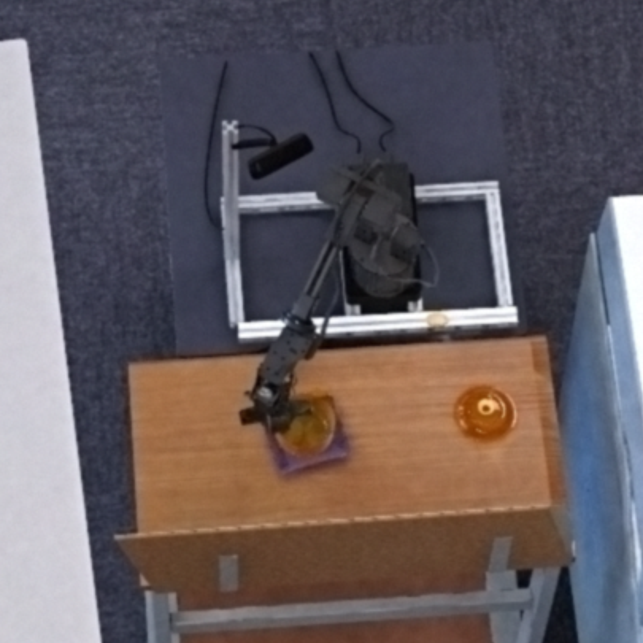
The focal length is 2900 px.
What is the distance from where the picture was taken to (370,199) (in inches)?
148.91

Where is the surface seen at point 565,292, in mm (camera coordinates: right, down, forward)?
(420, -49, 4973)

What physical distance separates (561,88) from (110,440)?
3.434 feet

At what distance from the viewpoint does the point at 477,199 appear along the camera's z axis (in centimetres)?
425.3

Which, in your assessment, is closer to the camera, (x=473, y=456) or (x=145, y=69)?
(x=473, y=456)

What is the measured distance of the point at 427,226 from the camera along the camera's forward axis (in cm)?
423.6

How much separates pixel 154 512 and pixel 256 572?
178 mm

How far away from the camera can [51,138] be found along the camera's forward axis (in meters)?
5.091

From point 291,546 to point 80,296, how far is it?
1.206 meters

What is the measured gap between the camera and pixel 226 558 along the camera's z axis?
3.867 metres

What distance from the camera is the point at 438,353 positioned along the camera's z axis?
412.2 centimetres

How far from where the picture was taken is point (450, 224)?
4238 mm

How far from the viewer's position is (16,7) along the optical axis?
5.215m

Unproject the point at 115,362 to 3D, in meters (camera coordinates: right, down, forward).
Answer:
(-0.349, 0.070, 4.895)

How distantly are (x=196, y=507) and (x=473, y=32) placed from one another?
1.502m

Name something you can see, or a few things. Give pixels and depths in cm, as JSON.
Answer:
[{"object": "transparent orange lid", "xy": [491, 413], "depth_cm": 406.3}]

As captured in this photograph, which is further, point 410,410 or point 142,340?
point 142,340
